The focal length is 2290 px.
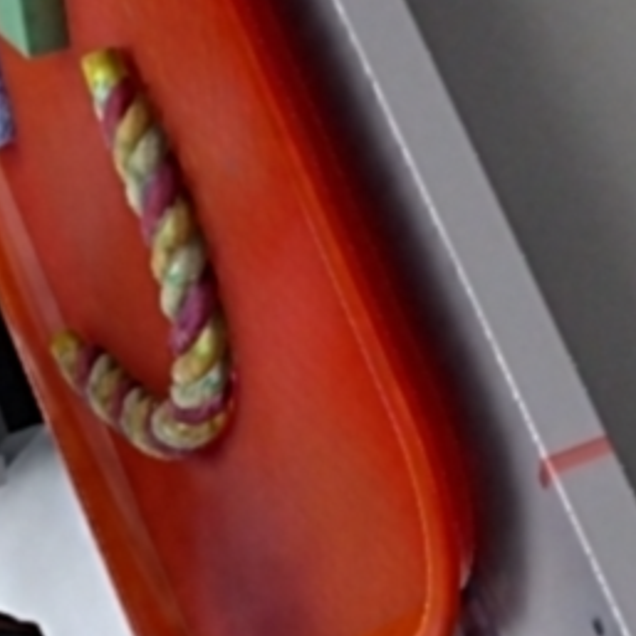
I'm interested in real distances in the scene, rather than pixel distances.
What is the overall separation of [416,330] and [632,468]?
0.206ft

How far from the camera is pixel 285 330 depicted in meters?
0.627

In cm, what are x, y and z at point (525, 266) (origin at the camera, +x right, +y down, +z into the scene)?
(4.9, -1.2, 54.1)

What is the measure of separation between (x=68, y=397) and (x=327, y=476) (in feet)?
0.673

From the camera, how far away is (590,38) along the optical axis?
595 millimetres

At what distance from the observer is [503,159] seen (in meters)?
0.576

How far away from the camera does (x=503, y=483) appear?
0.549 metres

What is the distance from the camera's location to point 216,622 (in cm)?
76.4

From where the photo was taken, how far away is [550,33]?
0.592 m

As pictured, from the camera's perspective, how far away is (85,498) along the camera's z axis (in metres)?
0.810

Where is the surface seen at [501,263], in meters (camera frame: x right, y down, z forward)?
(0.043, -0.013, 0.540)

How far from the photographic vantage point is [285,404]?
2.114ft

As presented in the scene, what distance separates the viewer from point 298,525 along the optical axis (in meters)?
0.665

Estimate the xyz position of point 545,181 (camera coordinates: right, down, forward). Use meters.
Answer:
(0.057, -0.034, 0.577)
